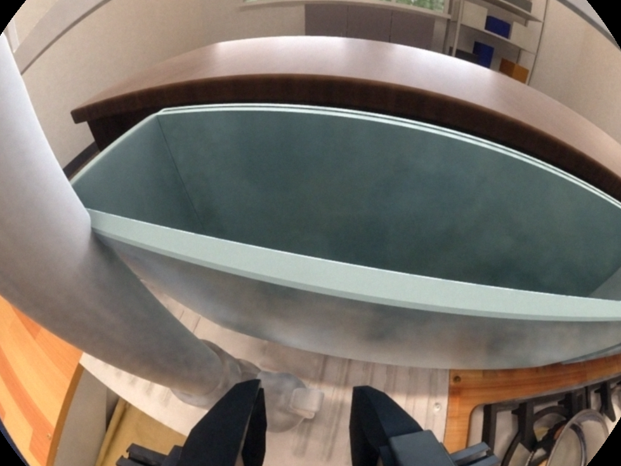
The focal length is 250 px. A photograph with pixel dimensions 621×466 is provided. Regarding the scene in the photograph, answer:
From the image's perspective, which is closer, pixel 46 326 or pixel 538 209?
pixel 46 326

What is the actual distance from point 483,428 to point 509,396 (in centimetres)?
4.8

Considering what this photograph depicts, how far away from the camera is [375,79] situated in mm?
162

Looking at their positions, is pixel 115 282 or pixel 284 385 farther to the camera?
pixel 284 385

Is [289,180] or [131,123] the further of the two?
[131,123]

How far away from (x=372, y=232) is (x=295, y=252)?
0.036 meters

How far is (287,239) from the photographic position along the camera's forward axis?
0.339ft

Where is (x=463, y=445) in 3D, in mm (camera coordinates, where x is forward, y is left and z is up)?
(116, -116, -160)

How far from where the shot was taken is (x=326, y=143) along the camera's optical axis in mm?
68

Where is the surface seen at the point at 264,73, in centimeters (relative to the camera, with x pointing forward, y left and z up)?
(17.4, 3.7, 13.1)

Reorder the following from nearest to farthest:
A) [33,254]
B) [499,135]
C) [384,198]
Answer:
[33,254]
[384,198]
[499,135]

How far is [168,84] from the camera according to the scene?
0.617ft

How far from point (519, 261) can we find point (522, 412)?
0.143 m

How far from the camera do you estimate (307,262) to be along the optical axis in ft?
0.099

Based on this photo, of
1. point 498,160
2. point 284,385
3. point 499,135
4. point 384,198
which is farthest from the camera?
point 499,135

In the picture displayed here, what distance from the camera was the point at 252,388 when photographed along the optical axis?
0.070 m

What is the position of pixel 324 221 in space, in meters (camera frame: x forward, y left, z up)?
(0.091, -0.005, 0.004)

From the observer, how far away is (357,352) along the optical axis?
93mm

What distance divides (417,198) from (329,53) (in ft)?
0.918

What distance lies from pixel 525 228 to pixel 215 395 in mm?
146

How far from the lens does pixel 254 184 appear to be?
0.280ft

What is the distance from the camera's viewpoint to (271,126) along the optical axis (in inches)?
2.64

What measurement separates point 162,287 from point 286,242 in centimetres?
5.3
